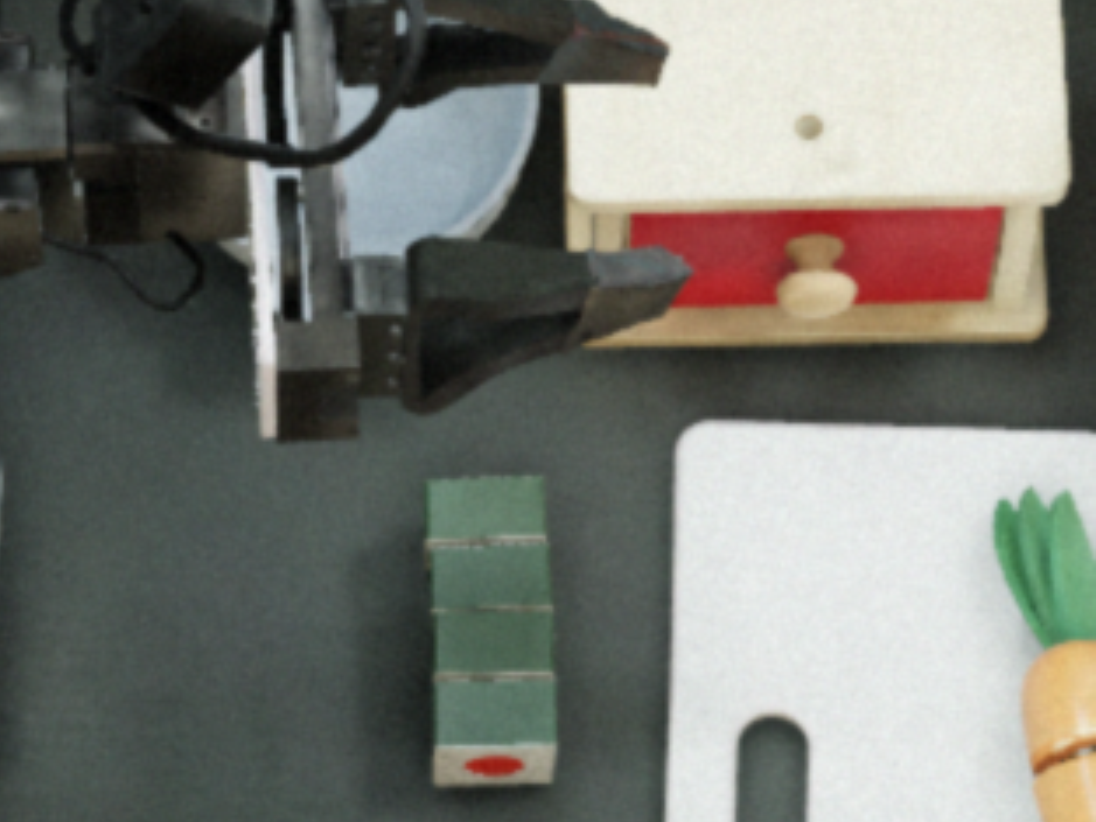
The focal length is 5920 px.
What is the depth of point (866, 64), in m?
1.781
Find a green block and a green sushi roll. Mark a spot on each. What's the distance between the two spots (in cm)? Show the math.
Green block: pixel (467, 638), depth ~ 179.3 cm
Green sushi roll: pixel (470, 571), depth ~ 180.2 cm
Difference across the image ~ 2.0 cm
Depth difference = 180.2 - 179.3 = 0.9 cm
Distance = sqrt(difference across the image**2 + depth difference**2) = sqrt(2.0**2 + 0.9**2) = 2.2 cm
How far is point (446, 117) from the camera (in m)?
1.899
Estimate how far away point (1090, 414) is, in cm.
185.1
